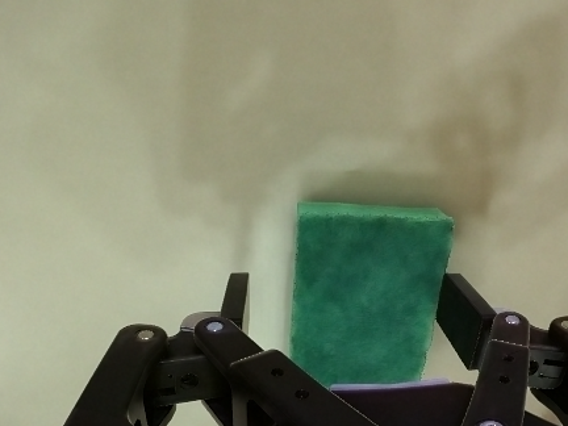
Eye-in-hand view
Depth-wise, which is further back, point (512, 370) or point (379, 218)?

point (379, 218)

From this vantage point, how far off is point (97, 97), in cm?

15.9

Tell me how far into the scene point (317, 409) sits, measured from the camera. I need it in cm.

7.5

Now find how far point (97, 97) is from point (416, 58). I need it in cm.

13.1

